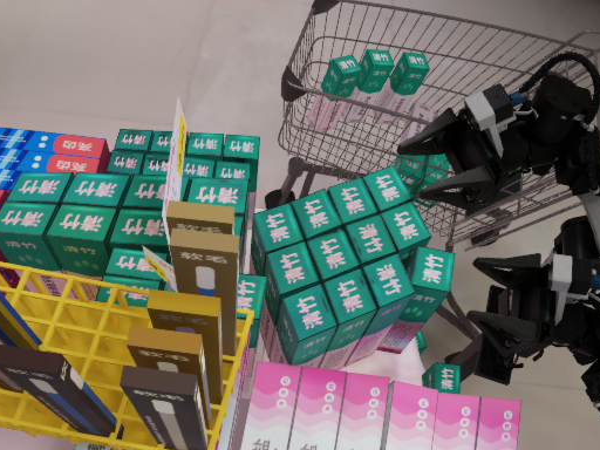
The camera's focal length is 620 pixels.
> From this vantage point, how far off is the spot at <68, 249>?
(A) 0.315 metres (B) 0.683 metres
(B) 0.683 metres
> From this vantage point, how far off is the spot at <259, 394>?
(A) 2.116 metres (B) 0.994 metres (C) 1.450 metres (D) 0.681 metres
(D) 0.681 metres
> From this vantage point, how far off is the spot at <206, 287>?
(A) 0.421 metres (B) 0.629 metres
(A) 0.421 metres
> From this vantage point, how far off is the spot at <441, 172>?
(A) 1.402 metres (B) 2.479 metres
(A) 1.402 metres
